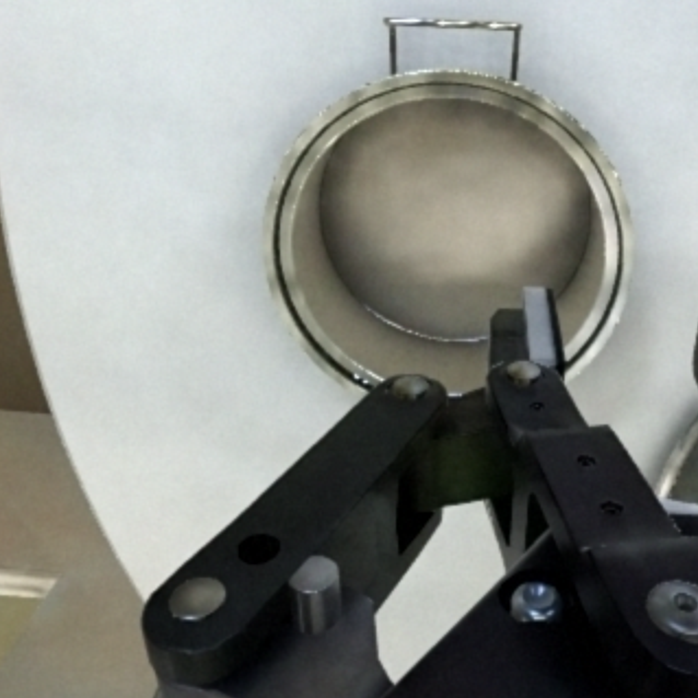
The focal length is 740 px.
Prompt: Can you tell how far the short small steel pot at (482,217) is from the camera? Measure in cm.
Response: 22.8cm

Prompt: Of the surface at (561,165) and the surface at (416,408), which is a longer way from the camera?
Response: the surface at (561,165)

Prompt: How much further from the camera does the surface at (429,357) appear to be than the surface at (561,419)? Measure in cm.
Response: 13.4cm

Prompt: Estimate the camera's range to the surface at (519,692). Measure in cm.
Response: 6.9cm

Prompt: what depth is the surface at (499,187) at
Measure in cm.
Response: 22.3cm

